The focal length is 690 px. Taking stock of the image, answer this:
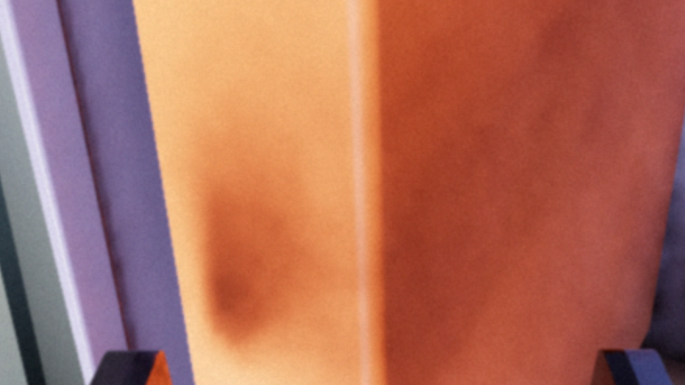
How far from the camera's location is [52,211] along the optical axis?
0.378ft

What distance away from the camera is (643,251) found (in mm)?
249

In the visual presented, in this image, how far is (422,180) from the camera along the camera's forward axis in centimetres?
9.6

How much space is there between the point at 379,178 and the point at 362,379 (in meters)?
0.031

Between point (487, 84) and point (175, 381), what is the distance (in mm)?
90

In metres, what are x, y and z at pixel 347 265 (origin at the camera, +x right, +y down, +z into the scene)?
(0.001, 0.010, 0.093)

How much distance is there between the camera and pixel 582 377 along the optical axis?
0.210 m

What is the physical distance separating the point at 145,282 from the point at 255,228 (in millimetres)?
44

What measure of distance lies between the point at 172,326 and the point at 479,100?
0.259ft

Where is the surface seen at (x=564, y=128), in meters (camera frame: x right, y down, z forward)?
(0.046, -0.013, 0.142)

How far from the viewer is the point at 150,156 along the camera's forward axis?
5.08 inches

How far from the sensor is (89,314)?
12.6 centimetres

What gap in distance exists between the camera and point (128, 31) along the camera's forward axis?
119 millimetres

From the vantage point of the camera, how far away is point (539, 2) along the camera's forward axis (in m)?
0.116

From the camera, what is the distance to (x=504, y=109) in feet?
0.374

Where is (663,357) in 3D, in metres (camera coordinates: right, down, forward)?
(0.144, 0.074, 0.305)

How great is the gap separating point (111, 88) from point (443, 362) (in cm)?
7.2

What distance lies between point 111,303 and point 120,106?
36 millimetres
